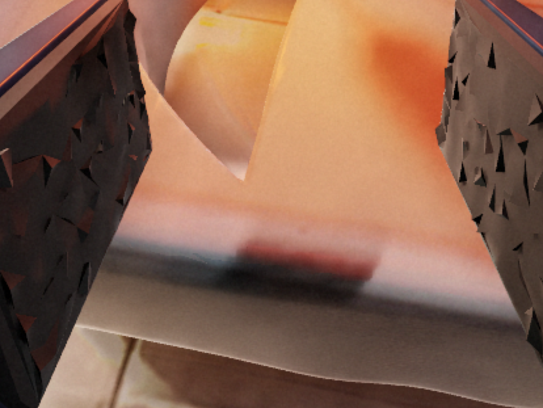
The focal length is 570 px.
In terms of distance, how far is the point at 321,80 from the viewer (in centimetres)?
12.4

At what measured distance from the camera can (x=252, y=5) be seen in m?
0.212

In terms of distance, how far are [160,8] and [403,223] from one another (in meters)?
0.117

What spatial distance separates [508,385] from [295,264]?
5.8cm

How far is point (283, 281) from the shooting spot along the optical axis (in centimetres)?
10.5

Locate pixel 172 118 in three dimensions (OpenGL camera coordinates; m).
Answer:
(-0.020, 0.018, -0.118)

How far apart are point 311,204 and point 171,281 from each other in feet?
0.099

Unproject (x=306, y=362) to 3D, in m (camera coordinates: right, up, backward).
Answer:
(0.008, -0.037, -0.134)

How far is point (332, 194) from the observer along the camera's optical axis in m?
0.109

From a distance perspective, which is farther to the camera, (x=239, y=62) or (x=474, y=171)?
(x=239, y=62)

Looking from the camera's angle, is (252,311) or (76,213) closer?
(76,213)

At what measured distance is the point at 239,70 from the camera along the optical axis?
0.641 feet

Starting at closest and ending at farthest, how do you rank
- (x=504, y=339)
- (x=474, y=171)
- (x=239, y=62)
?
(x=474, y=171) < (x=504, y=339) < (x=239, y=62)

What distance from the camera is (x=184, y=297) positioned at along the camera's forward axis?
115 mm

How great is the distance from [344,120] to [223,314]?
0.048m

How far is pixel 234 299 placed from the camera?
11.2 centimetres

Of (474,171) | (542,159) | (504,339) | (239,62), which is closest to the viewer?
(542,159)

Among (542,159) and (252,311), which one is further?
(252,311)

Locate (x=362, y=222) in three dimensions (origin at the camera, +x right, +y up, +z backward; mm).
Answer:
(17, -3, -106)

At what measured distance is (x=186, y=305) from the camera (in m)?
0.119

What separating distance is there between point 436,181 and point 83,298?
7.1 centimetres

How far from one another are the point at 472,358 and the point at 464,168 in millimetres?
56

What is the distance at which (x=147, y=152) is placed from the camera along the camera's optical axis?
0.302 ft
